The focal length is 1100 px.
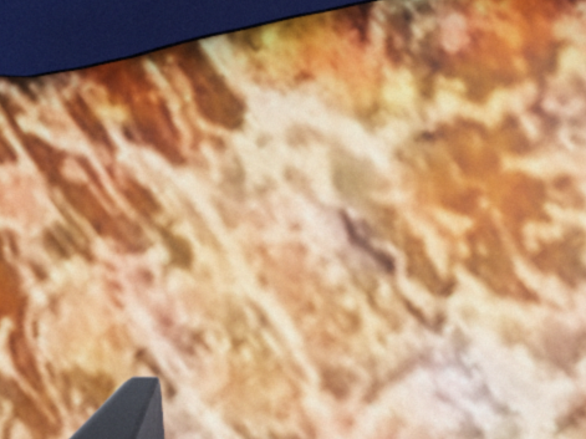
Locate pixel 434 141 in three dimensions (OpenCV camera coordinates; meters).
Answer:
(0.032, -0.018, 0.246)

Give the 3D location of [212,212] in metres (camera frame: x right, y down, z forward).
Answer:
(-0.019, -0.002, 0.253)

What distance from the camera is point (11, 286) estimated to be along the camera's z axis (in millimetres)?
259

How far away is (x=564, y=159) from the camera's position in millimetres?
243

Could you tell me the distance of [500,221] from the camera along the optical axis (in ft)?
0.805

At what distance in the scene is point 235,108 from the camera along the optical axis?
0.821ft

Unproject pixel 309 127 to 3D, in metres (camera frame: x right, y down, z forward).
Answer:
(0.004, -0.021, 0.249)

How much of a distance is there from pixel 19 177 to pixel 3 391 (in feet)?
0.166

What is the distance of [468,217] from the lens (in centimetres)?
24.6

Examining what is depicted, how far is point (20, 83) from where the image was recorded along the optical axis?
10.06 inches

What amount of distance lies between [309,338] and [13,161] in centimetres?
8.1

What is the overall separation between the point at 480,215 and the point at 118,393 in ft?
0.513

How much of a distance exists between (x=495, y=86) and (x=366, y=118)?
0.097ft

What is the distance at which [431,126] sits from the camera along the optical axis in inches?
9.66

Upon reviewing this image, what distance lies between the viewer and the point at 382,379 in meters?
0.251

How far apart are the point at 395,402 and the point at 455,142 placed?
0.060 meters

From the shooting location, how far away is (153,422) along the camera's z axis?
4.04 inches
